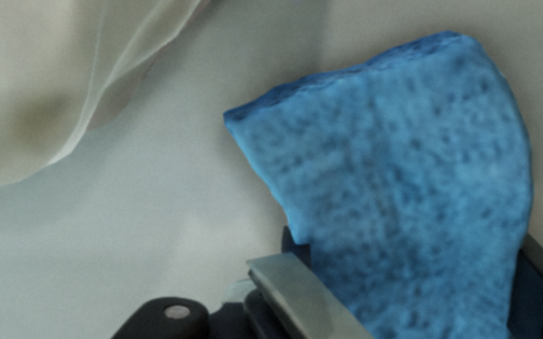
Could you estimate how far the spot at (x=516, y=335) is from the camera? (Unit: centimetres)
About 14.5 centimetres from the camera.
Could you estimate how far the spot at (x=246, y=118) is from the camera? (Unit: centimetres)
About 14.1 centimetres from the camera.
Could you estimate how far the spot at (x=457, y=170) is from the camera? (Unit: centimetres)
About 14.4 centimetres from the camera.
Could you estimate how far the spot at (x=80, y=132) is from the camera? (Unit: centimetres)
About 12.7 centimetres from the camera.
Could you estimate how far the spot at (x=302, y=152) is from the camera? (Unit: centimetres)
About 14.3 centimetres from the camera.
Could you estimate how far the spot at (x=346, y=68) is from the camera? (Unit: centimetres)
About 15.5 centimetres from the camera.
